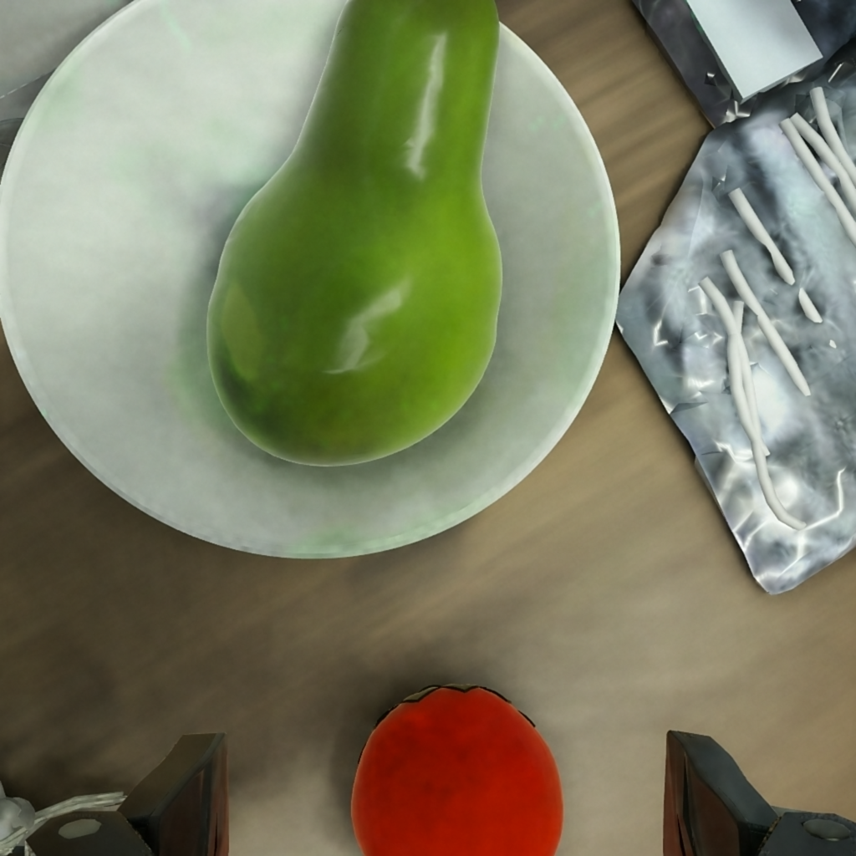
Alignment to the green pear @ (352, 222), two components please: lateral and vertical. Roughly is fine. Reply in plain English. Answer: Move the gripper 2 cm to the left and 9 cm up.
displacement to point (143, 525), fingertip origin, gripper axes
Roughly is fine. Reply in plain English. Answer: 7 cm to the left, 3 cm up and 8 cm forward to reach point (143, 525).
How far is it, along the gripper's heading, from the fingertips to the green pear @ (352, 222)? Roughly is fine. Reply in plain English. Answer: 2 cm ahead.
